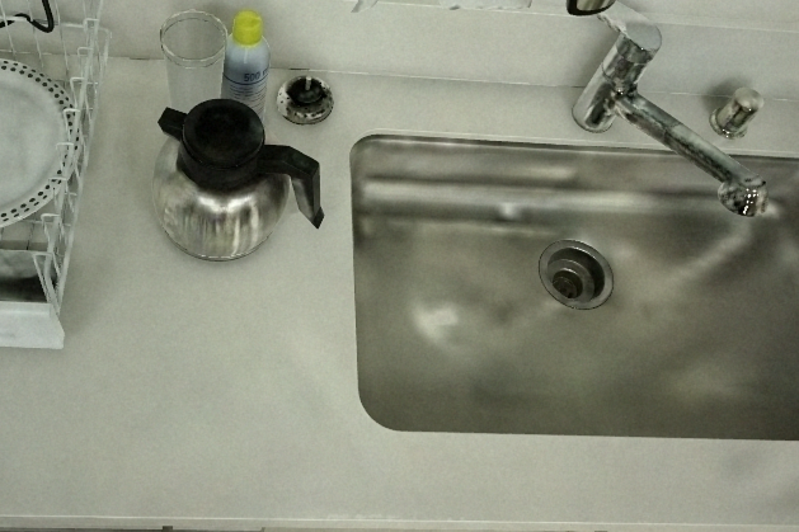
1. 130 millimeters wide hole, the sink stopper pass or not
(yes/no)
Yes.
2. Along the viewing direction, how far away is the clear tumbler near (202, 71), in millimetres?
1045 millimeters.
